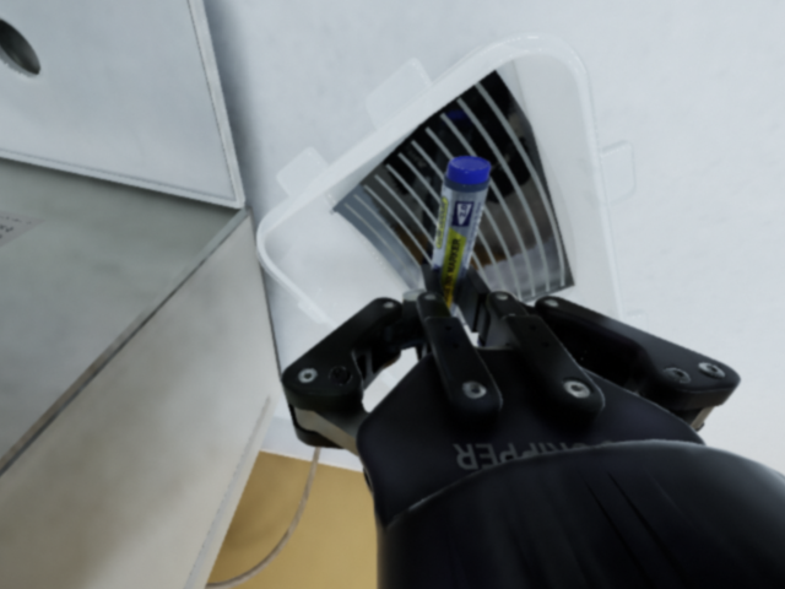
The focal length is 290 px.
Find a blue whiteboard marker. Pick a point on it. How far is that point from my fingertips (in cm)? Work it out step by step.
Where the fingertips would meet: at (445, 279), depth ≈ 16.5 cm
Blue whiteboard marker: at (463, 183), depth ≈ 11.0 cm
Forward = object depth − fingertip depth = 11.0 − 16.5 = -5.5 cm
Right of the fingertips ≈ -0.5 cm
Down from the fingertips ≈ -3.0 cm
Total distance = √(forward² + right² + down²) = √((-5.5)² + (-0.5)² + (-3.0)²) = 6.3 cm
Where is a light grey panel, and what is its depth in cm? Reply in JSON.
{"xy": [206, 59], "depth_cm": 11.7}
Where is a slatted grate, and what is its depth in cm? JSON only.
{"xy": [532, 250], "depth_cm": 17.8}
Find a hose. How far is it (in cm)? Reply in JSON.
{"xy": [211, 587], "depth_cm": 30.9}
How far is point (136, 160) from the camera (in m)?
0.152
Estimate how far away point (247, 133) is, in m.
0.156
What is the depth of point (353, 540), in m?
0.391
